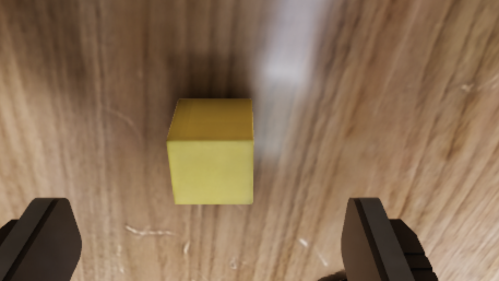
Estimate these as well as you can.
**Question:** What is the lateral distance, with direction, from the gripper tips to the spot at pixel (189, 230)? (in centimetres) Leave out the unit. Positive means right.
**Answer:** -1.6

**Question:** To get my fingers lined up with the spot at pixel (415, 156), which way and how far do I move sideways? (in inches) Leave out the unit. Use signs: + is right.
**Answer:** +3.0

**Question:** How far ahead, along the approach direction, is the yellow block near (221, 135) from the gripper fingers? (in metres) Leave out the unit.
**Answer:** 0.020

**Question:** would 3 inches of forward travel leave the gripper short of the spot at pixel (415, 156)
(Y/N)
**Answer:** N

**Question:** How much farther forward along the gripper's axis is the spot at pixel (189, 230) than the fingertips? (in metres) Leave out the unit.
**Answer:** 0.044

